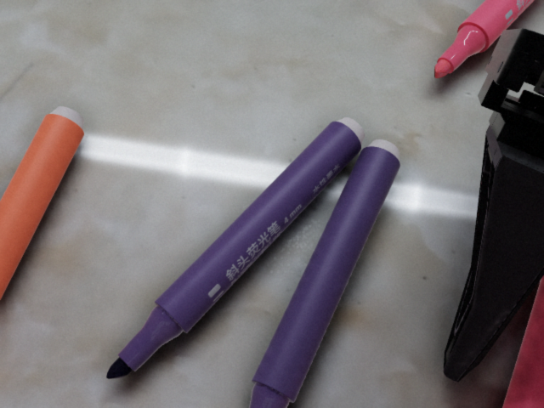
**Is the pink pen at <471, 33> set back farther from the camera than the purple pen at <303, 327>? True or false?**
True.

**How much distance lies between the pink pen at <471, 33> and the orange pen at <46, 172>, point to point?**
Around 173 mm.

**Calculate the distance from the purple pen at <303, 327> to the spot at pixel <198, 11>.**
Around 150 mm, point to point.

**For the spot at pixel <116, 36> and the orange pen at <46, 172>, which is farther from the camera?**
I think the spot at pixel <116, 36>.

